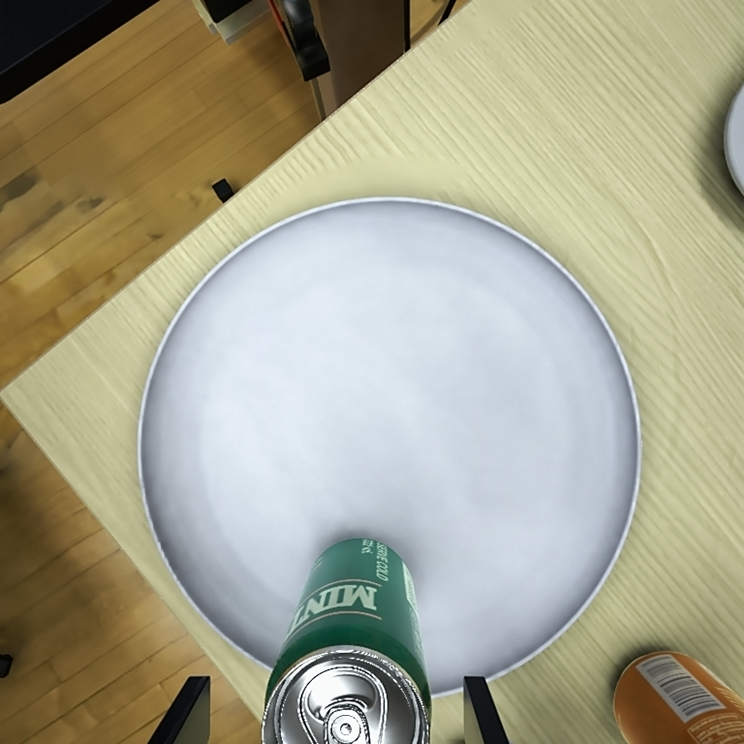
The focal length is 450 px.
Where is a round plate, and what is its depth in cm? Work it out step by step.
Pixel: (513, 505)
Edges: (141, 401), (639, 482)
Size in the image = √((639 − 141)² + (482 − 401)²) = 505 px
Physical size ≈ 27.0 cm
Distance from the camera = focal length × physical size ÷ size in the image = 450 × 27.0 ÷ 505 = 24.1 cm
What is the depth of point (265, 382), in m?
0.251
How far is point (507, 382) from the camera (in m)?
0.249
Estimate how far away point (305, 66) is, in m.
0.309
